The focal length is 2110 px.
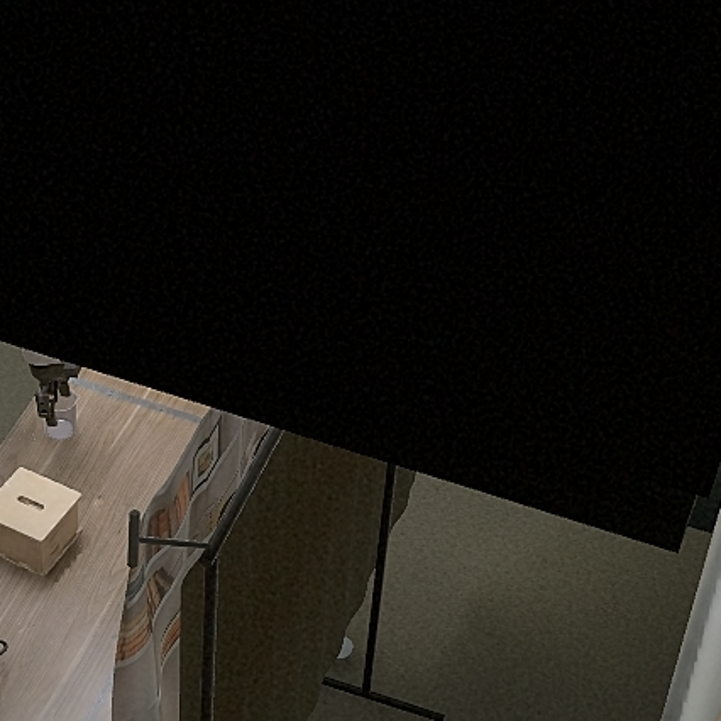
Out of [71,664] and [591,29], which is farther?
[71,664]

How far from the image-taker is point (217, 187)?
8.543ft

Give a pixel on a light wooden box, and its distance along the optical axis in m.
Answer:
(5,537), 4.192 m

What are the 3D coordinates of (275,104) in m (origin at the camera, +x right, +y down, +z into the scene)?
(-0.111, -0.332, 2.738)

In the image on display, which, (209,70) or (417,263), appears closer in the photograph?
(417,263)

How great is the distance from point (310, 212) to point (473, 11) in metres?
0.510

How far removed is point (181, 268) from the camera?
2.487m

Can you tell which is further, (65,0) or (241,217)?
(65,0)

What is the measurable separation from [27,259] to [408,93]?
0.589 meters

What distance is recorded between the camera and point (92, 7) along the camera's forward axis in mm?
2870

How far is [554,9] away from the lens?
2945mm

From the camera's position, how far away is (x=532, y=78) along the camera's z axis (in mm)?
2819

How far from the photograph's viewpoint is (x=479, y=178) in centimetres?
265.3

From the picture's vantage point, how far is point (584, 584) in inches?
214.69

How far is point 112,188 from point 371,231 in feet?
1.059

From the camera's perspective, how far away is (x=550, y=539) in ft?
18.246

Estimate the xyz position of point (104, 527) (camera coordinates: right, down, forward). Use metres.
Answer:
(-0.524, 0.341, 4.316)

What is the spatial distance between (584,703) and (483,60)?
2666 millimetres
